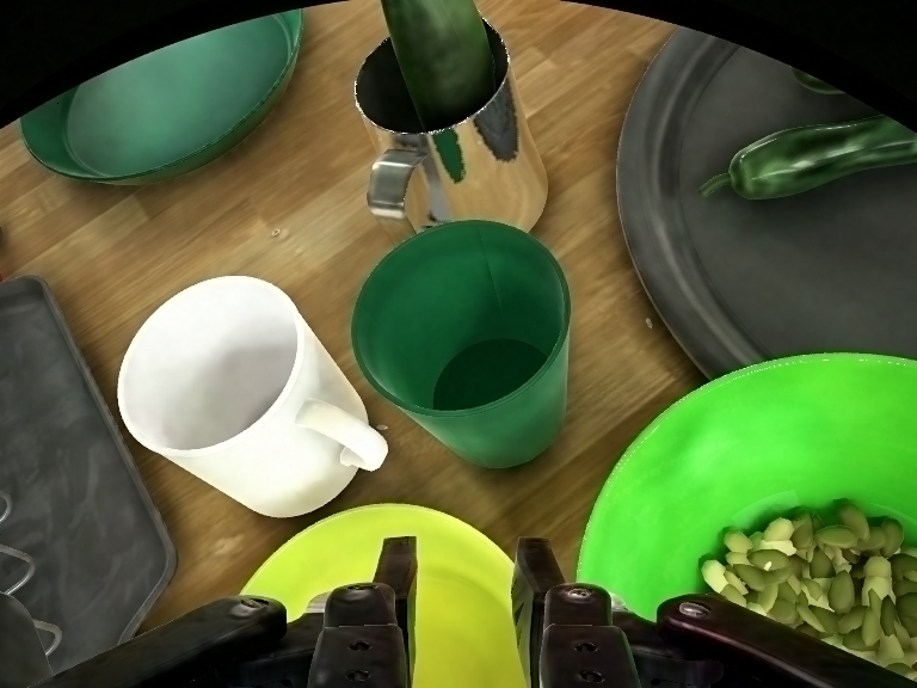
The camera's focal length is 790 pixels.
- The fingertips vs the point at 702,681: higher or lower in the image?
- The fingertips are higher in the image.
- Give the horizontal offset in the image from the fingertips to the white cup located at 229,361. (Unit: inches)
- Roughly 3.9 inches to the left.
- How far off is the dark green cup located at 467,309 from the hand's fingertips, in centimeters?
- 15.7 centimeters from the fingertips.
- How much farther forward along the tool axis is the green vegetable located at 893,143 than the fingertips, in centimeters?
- 15.8 centimeters in the pointing direction.
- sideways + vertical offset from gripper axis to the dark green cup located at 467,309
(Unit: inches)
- Go 0.1 inches to the right and 2.3 inches up.
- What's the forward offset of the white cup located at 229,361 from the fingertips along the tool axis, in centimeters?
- Still 15.6 centimeters.
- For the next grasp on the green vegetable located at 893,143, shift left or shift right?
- It's right for the green vegetable located at 893,143.
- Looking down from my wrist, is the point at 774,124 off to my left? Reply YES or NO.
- NO
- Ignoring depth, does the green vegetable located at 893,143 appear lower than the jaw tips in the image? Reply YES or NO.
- NO.
